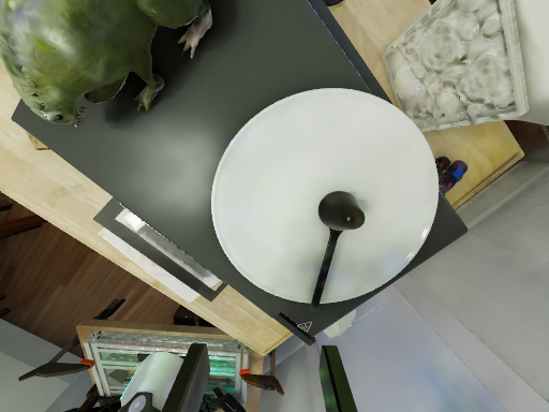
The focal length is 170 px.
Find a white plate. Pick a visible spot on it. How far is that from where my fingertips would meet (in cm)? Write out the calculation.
Where the fingertips would meet: at (265, 346), depth ≈ 8.7 cm
White plate: at (392, 165), depth ≈ 12.9 cm
Ahead = object depth − fingertip depth = 12.9 − 8.7 = 4.2 cm
Right of the fingertips ≈ 9.6 cm
Down from the fingertips ≈ -10.5 cm
Distance = √(ahead² + right² + down²) = √(4.2² + 9.6² + (-10.5)²) = 14.8 cm
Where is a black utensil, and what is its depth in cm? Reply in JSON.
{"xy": [332, 208], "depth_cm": 12.6}
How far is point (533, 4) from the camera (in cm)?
14.1
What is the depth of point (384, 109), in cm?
11.0
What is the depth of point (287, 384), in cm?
140.4
